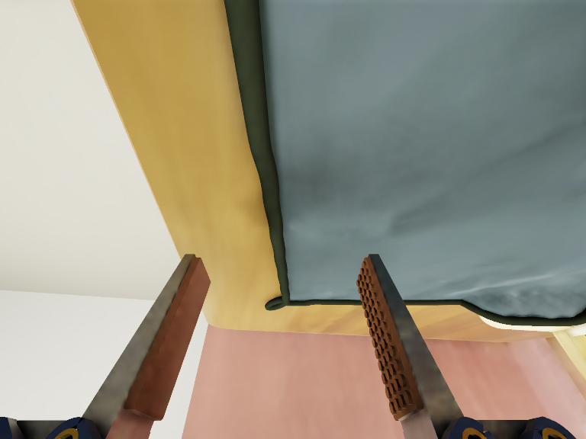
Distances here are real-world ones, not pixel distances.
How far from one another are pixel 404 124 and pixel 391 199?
3.7 cm

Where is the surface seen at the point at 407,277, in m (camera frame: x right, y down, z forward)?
(0.091, 0.047, 0.168)

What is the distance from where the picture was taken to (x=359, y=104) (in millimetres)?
66

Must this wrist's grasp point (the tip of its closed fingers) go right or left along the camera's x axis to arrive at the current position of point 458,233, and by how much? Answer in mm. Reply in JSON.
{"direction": "right", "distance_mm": 99}

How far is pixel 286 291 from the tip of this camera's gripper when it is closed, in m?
0.084

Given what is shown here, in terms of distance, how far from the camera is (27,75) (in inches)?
27.86

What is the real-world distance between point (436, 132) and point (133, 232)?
1.766 metres

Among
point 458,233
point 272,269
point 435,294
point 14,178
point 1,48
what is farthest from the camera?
point 14,178

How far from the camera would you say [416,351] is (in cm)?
6.6

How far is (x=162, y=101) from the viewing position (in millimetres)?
71

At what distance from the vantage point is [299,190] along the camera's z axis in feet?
0.312

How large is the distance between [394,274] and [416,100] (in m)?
0.133

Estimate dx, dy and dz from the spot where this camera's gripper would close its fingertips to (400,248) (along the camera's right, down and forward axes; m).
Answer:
(0.073, 0.001, 0.019)

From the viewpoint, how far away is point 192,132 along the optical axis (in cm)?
8.0

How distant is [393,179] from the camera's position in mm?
90

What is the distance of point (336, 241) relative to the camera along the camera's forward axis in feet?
0.417

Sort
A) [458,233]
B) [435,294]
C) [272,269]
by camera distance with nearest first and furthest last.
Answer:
[458,233] < [272,269] < [435,294]

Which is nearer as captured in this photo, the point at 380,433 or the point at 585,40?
the point at 585,40

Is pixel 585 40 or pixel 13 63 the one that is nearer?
pixel 585 40

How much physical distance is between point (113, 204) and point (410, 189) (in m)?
1.551

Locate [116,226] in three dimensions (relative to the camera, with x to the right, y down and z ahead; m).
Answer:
(-1.147, 0.047, 1.373)

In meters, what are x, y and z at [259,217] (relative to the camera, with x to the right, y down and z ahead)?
(-0.019, -0.001, 0.120)

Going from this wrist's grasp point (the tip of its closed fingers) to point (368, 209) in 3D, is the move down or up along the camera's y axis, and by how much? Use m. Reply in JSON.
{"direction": "up", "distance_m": 0.022}

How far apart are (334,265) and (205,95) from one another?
0.126 m

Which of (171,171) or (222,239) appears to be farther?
(222,239)

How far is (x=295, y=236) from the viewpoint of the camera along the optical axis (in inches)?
4.87
